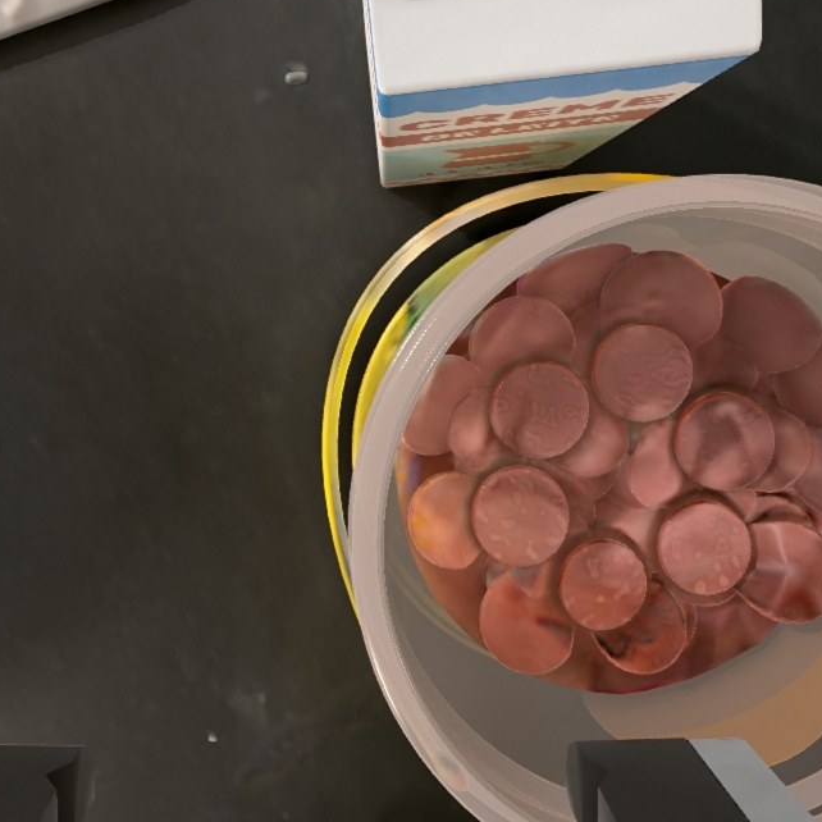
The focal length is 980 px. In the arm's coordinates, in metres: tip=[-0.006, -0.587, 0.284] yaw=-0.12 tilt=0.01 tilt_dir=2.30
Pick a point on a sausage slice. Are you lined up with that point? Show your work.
Sausage slice: pixel (526, 496)
Where the gripper would land: (345, 397)
Gap right in the picture ≈ 0.064 m
Gap up in the picture ≈ -0.027 m
Picture right, in the arm's axes = (cos(yaw), sin(yaw)) = (cos(-0.12), sin(-0.12)) = (0.993, -0.120)
Picture up, in the arm's axes = (-sin(yaw), cos(yaw)) = (0.120, 0.993)
Move = gap right · picture right + gap up · picture up = 0.064 · (0.993, -0.120) + (-0.027) · (0.120, 0.993) = (0.060, -0.034) m
New position = tip + move = (-0.006, -0.587) + (0.060, -0.034) = (0.054, -0.621) m
Length of the move = √(0.060² + (-0.034)²) = 0.069 m
Lined up (within 0.02 m)? 0.069 ≥ 0.02, so no
